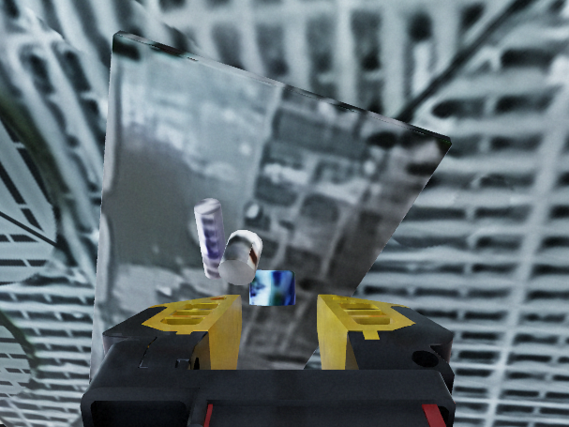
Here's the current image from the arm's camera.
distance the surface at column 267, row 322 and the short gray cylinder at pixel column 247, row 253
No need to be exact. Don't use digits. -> Five centimetres.
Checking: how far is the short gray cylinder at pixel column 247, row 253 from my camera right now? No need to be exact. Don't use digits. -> Seventeen centimetres.
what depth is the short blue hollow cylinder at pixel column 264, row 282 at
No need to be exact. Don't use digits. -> Seventeen centimetres.
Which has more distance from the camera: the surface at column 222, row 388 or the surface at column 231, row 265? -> The surface at column 231, row 265.
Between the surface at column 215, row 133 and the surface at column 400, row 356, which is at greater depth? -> The surface at column 215, row 133.
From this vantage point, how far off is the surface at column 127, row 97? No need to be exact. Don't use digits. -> Fifteen centimetres.
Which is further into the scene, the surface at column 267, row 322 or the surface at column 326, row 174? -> The surface at column 267, row 322.
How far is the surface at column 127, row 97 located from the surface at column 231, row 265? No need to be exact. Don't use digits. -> Seven centimetres.
